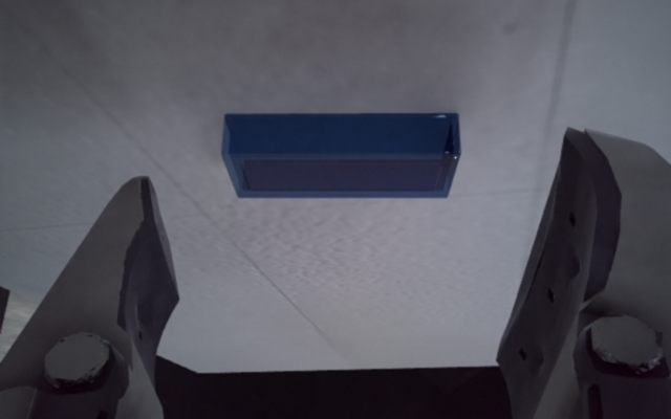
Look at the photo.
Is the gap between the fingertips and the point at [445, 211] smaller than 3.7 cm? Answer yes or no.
No.

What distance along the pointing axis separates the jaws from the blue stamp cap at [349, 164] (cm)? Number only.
0.6

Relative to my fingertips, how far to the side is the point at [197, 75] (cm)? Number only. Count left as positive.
2.8

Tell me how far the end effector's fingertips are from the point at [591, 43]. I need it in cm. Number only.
5.2

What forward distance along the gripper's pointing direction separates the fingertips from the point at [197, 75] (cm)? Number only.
0.9

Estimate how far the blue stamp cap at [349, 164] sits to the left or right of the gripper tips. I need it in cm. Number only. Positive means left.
-0.1

